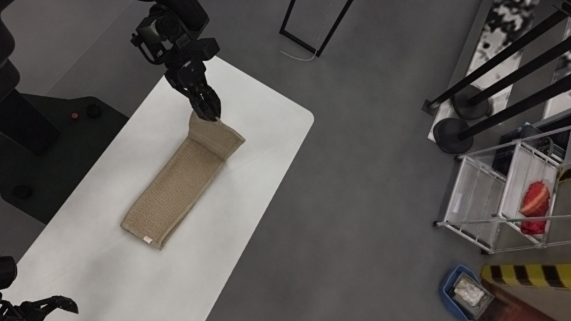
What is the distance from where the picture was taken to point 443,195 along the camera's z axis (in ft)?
8.028

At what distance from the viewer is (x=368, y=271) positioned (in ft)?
7.136

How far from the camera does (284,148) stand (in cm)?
141.2

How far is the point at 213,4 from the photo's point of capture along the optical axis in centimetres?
245.3

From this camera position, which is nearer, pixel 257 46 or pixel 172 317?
pixel 172 317

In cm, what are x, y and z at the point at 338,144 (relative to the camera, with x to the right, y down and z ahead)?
(35.0, -10.4, 237.0)

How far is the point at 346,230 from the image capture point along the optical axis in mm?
2215

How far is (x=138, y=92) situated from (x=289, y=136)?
3.957 ft

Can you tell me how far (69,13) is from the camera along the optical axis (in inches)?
86.58

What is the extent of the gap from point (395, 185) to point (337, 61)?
3.155ft

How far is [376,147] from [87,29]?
6.506 feet

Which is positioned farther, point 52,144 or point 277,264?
point 277,264

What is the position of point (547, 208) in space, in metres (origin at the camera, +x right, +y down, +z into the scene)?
(1.445, 0.263, 1.973)

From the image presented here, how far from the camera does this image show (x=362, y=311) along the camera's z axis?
6.882 ft

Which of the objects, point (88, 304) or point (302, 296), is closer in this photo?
point (88, 304)

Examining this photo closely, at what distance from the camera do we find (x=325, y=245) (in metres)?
2.159

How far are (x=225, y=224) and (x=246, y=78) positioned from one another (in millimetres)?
597

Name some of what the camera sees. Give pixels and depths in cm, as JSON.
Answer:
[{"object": "post", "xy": [535, 97], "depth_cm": 198.5}, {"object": "rack", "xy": [524, 172], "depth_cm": 206.6}, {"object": "grey tray", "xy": [450, 292], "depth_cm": 221.0}, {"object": "red bag", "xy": [537, 202], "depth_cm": 196.0}, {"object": "long brown towel", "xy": [205, 161], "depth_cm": 130.9}]
